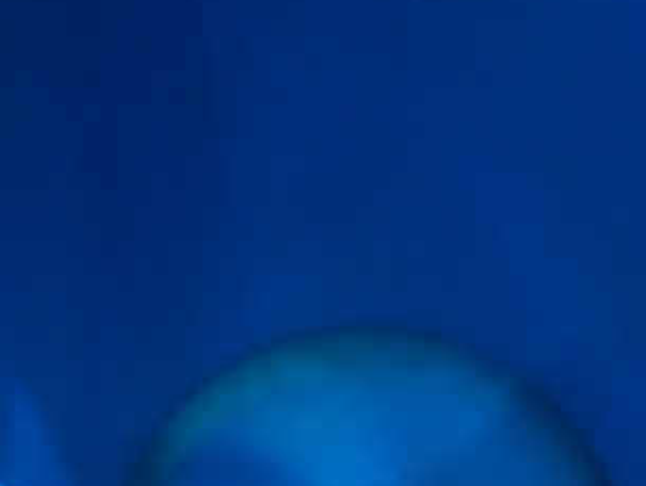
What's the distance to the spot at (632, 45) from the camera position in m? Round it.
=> I'd say 0.14 metres.
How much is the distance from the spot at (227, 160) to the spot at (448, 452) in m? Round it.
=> approx 0.05 metres
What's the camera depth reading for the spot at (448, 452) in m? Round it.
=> It's 0.18 metres away.
